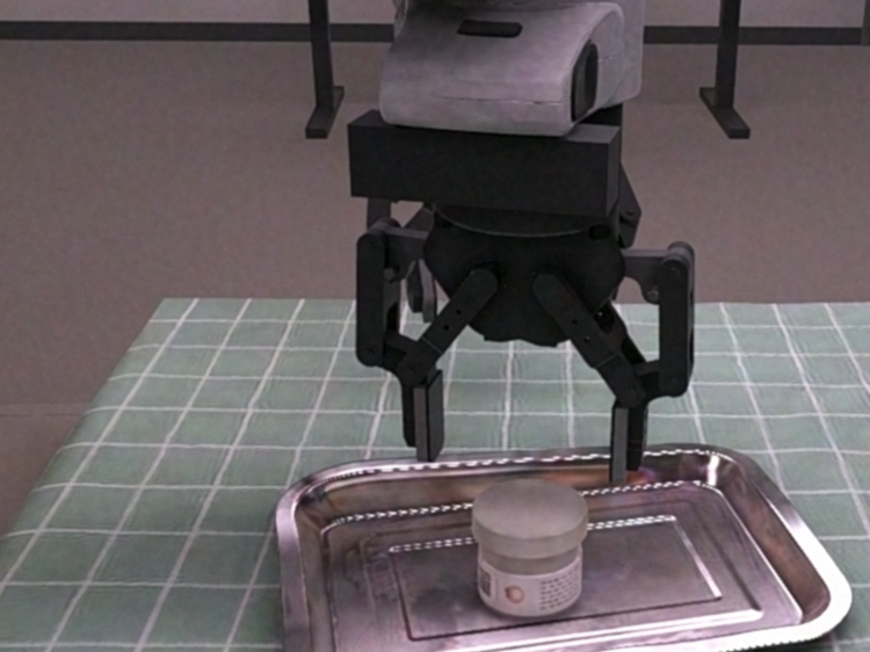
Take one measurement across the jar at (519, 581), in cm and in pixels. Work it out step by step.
True size ≈ 4.7 cm
Opposite edges: (479, 582), (580, 581)
Apparent size = √((580 − 479)² + (582 − 581)²) = 101 px
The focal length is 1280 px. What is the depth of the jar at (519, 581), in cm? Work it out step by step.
Distance from the camera = focal length × true size / apparent size = 1280 × 4.7 / 101 = 59.6 cm
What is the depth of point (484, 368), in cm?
84.1
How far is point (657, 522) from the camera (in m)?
0.668
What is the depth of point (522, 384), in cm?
82.0
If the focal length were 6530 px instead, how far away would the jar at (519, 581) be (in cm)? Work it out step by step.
Distance from the camera = focal length × true size / apparent size = 6530 × 4.7 / 101 = 303.9 cm
